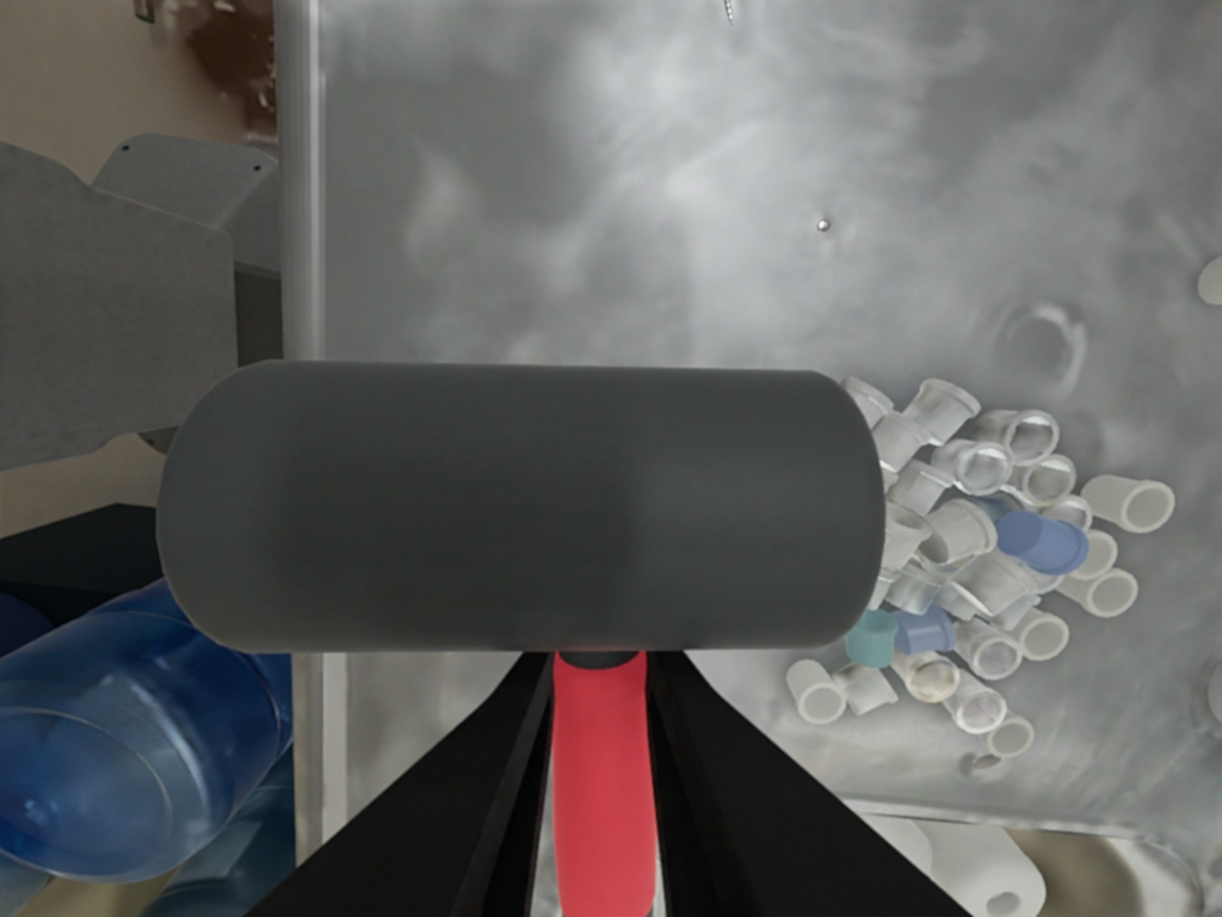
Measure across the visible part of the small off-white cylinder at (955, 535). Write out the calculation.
Actual span ≈ 2.0 cm
Endpoints: (946, 502), (961, 557)
Span in the image = √((961 − 946)² + (557 − 502)²) = 57 px
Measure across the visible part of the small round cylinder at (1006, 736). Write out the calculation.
Actual span ≈ 2.0 cm
Endpoints: (989, 751), (1026, 720)
Span in the image = √((1026 − 989)² + (751 − 720)²) = 48 px
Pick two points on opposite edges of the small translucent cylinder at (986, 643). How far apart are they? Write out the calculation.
Actual span ≈ 1.9 cm
Endpoints: (972, 669), (994, 629)
Span in the image = √((994 − 972)² + (669 − 629)²) = 46 px
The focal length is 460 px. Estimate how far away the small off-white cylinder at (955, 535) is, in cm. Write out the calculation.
Depth = focal length × actual span ÷ span in the image = 460 × 2.0 ÷ 57 = 16.1 cm
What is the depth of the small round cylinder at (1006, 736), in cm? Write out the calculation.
Depth = focal length × actual span ÷ span in the image = 460 × 2.0 ÷ 48 = 19.2 cm
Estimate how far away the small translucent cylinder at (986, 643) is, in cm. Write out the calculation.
Depth = focal length × actual span ÷ span in the image = 460 × 1.9 ÷ 46 = 19.0 cm
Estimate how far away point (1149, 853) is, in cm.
25.4
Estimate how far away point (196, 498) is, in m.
0.061
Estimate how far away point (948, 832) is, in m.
0.293
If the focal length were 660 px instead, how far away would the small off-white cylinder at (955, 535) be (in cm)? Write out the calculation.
Depth = focal length × actual span ÷ span in the image = 660 × 2.0 ÷ 57 = 23.2 cm
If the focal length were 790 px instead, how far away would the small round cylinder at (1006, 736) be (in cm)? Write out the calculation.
Depth = focal length × actual span ÷ span in the image = 790 × 2.0 ÷ 48 = 32.9 cm
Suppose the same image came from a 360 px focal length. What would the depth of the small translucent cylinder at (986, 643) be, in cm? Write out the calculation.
Depth = focal length × actual span ÷ span in the image = 360 × 1.9 ÷ 46 = 14.9 cm
